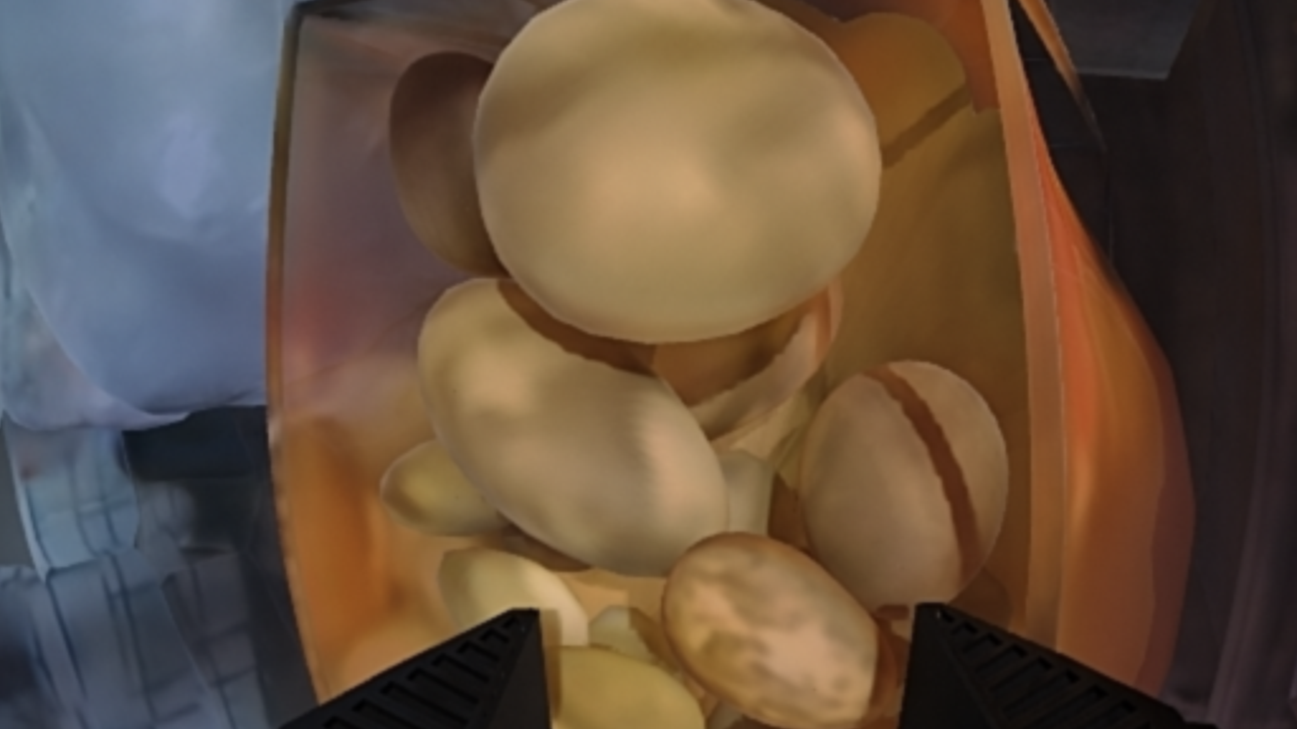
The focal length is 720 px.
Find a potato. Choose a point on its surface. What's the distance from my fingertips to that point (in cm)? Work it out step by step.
Where the fingertips would meet: pixel (727, 668), depth ~ 11.0 cm
Potato: pixel (586, 469), depth ~ 13.0 cm
Ahead = object depth - fingertip depth = 13.0 - 11.0 = 2.0 cm
Right of the fingertips ~ -2.5 cm
Down from the fingertips ~ -3.0 cm
Total distance = sqrt(ahead**2 + right**2 + down**2) = sqrt(2.0**2 + (-2.5)**2 + (-3.0)**2) = 4.4 cm
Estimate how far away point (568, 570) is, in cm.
24.6
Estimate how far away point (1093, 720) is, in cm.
7.0
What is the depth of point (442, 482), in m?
0.186
